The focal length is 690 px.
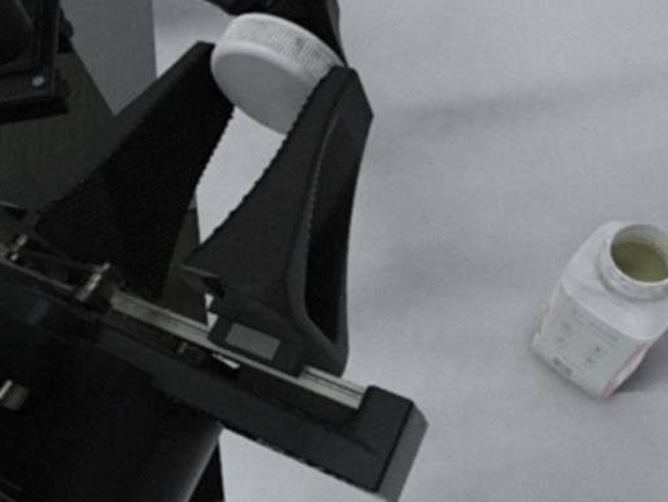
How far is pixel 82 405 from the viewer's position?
12.7 cm

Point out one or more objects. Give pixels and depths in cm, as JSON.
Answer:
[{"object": "yogurt drink bottle", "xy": [640, 293], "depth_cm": 32.9}]

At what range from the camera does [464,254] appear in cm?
47.6

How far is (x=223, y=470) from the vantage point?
1.386 feet

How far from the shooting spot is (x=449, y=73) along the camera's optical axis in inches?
21.87

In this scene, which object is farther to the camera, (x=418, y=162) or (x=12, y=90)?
(x=12, y=90)

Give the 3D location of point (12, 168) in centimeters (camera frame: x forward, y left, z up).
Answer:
(152.3, 70.3, 17.9)

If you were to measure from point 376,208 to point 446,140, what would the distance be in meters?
0.080

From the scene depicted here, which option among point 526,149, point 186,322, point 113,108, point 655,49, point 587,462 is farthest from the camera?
point 113,108

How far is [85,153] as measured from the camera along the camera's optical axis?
0.176m

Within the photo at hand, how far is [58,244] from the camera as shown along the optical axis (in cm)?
16.6

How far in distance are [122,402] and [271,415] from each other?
0.028m

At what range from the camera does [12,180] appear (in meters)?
0.171

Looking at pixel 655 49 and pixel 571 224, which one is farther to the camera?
pixel 655 49

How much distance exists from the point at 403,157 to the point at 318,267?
35.7cm

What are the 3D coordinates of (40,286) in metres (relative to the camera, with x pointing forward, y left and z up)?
(0.170, 0.072, -0.009)

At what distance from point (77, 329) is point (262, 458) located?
0.309 metres

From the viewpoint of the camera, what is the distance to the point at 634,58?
1.785ft
